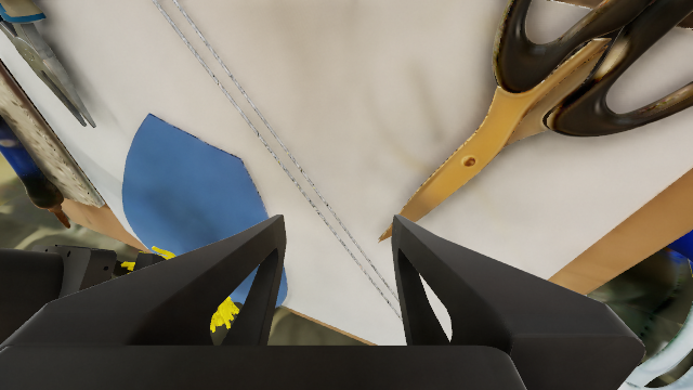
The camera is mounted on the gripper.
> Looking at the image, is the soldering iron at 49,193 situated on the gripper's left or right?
Left.
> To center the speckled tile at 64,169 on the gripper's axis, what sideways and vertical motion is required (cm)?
27.4 centimetres to the left, then 4.4 centimetres down.
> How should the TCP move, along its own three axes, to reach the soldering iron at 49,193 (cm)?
31.5 centimetres to the left, then 7.7 centimetres down, then 17.2 centimetres forward.
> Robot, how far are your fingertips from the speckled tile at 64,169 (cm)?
About 32.1 centimetres.
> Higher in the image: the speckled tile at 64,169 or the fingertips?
The speckled tile at 64,169.
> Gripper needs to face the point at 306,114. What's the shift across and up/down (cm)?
1.8 centimetres to the left, then 3.3 centimetres up.
